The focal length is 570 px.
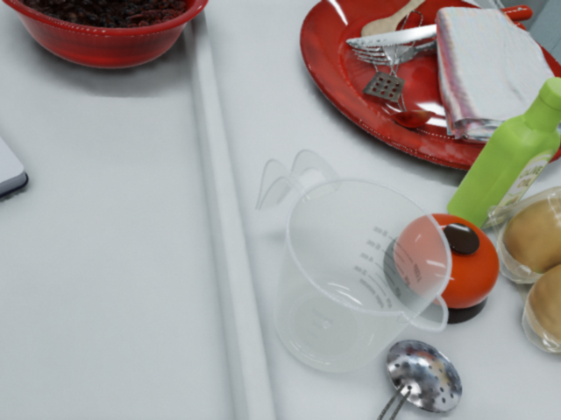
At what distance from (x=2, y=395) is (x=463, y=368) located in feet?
0.822

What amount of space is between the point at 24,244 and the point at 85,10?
0.220 m

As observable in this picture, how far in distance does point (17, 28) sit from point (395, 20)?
0.341m

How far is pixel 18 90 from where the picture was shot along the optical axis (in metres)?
0.412

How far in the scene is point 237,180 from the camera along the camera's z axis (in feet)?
1.321

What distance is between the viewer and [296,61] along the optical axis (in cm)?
50.8

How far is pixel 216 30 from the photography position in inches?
20.29

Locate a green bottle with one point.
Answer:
[489, 184]

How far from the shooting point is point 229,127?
43.6 centimetres

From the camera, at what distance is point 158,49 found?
17.00 inches

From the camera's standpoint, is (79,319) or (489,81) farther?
(489,81)

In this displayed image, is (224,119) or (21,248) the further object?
(224,119)

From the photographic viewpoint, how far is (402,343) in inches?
13.27

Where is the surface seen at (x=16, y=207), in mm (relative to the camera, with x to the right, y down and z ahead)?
(-160, -1, 347)

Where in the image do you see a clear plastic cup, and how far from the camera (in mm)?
(350, 298), 353 mm

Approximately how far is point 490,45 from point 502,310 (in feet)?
0.846

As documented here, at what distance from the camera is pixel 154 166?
391 millimetres

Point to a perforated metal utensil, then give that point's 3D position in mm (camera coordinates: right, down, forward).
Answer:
(431, 380), at (83, 94, 316)

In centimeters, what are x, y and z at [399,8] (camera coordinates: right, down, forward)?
(11.9, -20.2, 57.2)

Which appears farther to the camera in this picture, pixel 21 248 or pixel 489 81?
pixel 489 81
